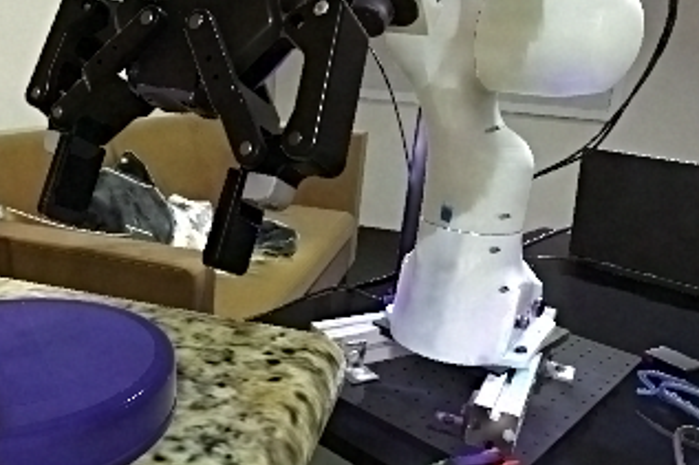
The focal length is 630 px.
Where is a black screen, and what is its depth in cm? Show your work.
Position in the image: (695, 247)
Edge pixels: (669, 288), (689, 161)
Span in pixels = sqrt((689 - 669)^2 + (288 - 161)^2) = 129 px
Physical span ≈ 24.8 cm
Depth = focal length * physical span / span in pixels = 630 * 24.8 / 129 = 121.1 cm
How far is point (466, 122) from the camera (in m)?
0.63
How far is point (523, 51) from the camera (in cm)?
56.7
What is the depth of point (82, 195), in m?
0.28
